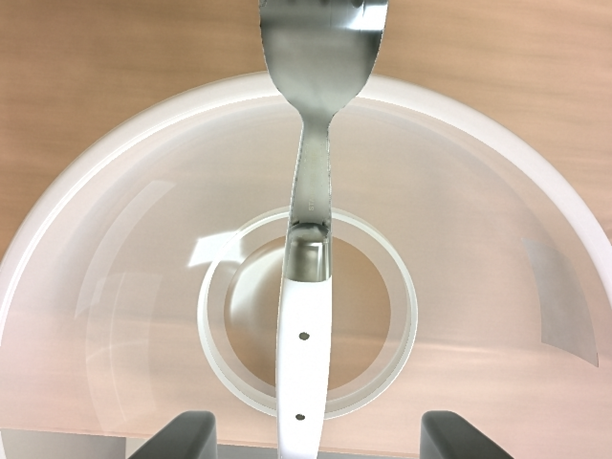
Homework: in the wrist camera image, how far above or below the gripper axis is the fork? Answer: Up 0.072m
Is point x=601, y=5 higher or lower than the gripper's aim point in the wrist camera, and by what distance? Answer: Up 0.090m
What lateral offset do the fingertips have to make up to be aligned with the fork? Answer: Right 0.001m
fingers to point x=532, y=26 how far Answer: Roughly 0.153m
Lateral offset, tool tip to point x=392, y=69? Answer: Right 0.025m
Point x=601, y=5 is on the left or the right of the end effector? Answer: Right
distance from camera to point x=392, y=69? Answer: Roughly 0.240m
